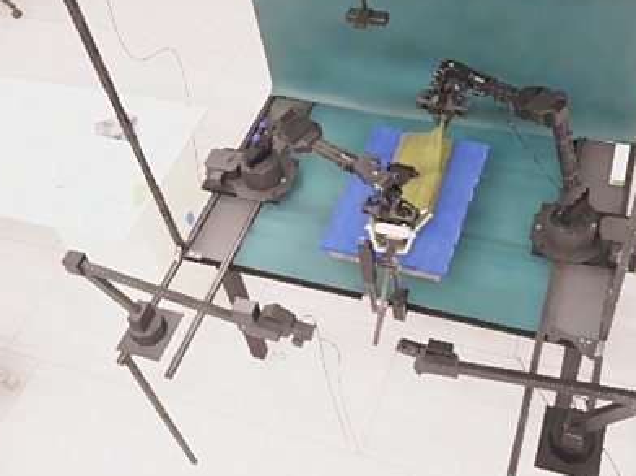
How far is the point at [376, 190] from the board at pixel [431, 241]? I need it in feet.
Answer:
1.0 ft.
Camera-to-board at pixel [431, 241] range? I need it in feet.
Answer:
7.1 ft.
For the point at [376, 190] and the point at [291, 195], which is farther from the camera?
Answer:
The point at [291, 195].
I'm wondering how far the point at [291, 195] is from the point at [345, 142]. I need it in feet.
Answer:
0.9 ft.
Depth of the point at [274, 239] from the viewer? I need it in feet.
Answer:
7.6 ft.
